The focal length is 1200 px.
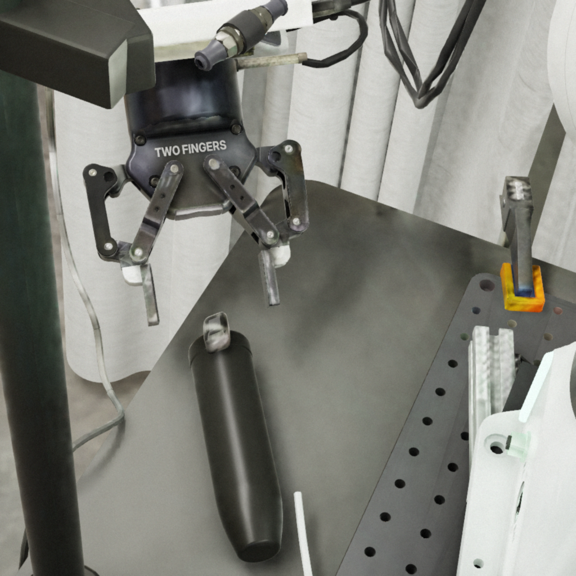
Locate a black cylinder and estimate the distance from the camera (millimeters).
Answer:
(230, 398), 731 millimeters

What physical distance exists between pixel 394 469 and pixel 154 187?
9.15 inches

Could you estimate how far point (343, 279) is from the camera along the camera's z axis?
0.853m

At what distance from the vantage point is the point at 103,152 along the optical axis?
58.24 inches

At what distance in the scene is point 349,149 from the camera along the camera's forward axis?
134.4 centimetres

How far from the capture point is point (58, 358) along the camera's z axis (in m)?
0.502

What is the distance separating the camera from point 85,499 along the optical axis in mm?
725

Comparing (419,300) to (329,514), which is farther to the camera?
(419,300)

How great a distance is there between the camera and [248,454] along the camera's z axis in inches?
27.80

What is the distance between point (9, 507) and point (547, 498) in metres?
1.255

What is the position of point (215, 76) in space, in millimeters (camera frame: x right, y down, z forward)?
(-46, -132, 751)

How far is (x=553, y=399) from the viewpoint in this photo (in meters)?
0.632

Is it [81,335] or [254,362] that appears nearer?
[254,362]

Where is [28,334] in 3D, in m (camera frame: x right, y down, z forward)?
(-0.103, 0.018, 0.478)

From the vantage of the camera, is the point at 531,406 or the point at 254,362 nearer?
the point at 531,406

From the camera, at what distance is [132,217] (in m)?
1.585

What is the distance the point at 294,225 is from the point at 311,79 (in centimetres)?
52.8

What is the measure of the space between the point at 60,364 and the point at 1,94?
0.151 m
